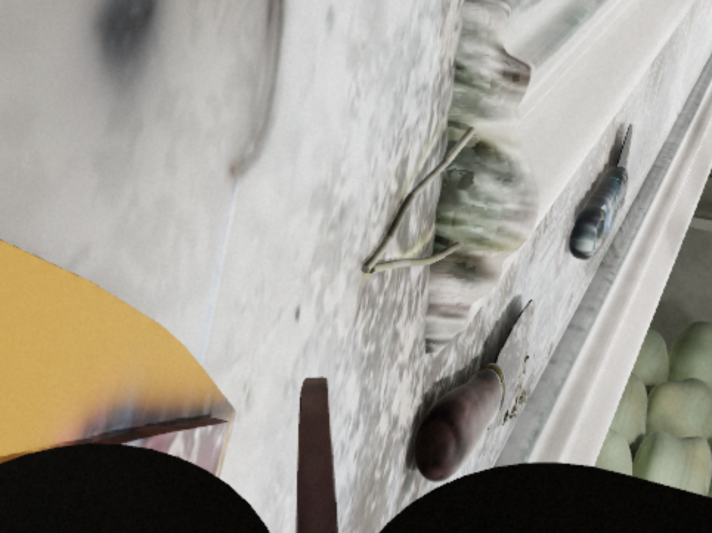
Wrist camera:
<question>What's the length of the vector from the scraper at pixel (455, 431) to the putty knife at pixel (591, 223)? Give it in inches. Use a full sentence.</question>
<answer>As the crow flies, the scraper at pixel (455, 431) to the putty knife at pixel (591, 223) is 12 inches.</answer>
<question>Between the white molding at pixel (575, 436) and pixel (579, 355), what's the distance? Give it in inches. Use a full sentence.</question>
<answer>The estimated distance from pixel (579, 355) to the white molding at pixel (575, 436) is 2 inches.</answer>
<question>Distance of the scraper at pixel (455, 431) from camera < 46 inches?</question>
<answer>yes</answer>
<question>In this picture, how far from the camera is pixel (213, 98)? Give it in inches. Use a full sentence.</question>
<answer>In this image, the depth of pixel (213, 98) is roughly 12 inches.</answer>
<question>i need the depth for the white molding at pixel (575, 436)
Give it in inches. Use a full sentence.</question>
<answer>The white molding at pixel (575, 436) is at a depth of 34 inches.</answer>
